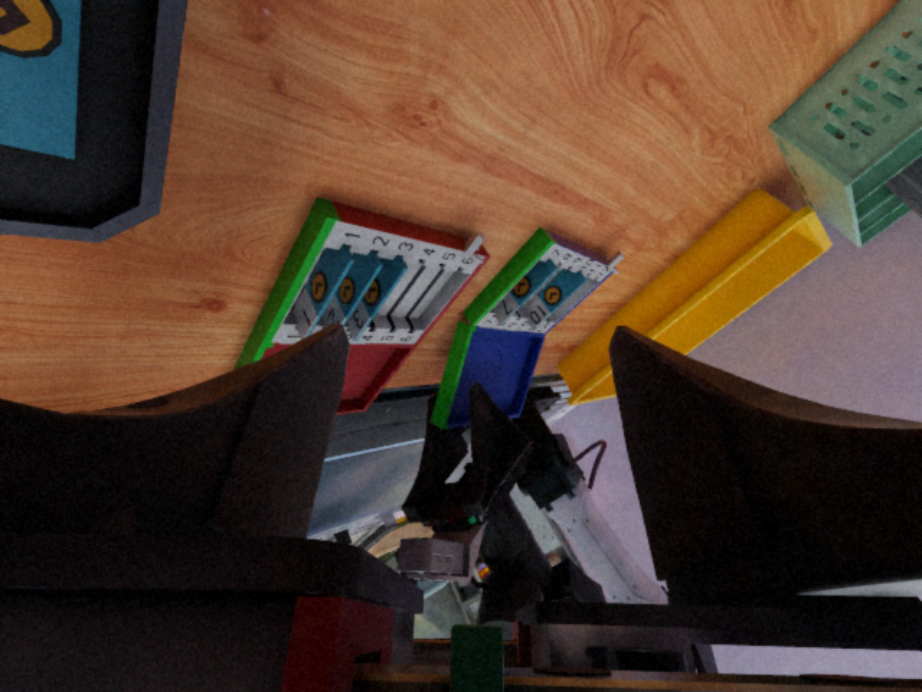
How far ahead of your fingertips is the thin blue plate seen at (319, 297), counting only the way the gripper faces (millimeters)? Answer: Approximately 90 millimeters
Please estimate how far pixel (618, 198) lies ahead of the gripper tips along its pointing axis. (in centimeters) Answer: Approximately 24.3 centimeters
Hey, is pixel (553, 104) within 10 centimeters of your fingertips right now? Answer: No
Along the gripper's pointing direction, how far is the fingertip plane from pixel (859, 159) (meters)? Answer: Approximately 0.256 meters
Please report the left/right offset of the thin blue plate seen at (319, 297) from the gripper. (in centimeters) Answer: Left by 9.7 centimeters
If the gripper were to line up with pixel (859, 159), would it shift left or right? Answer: Right
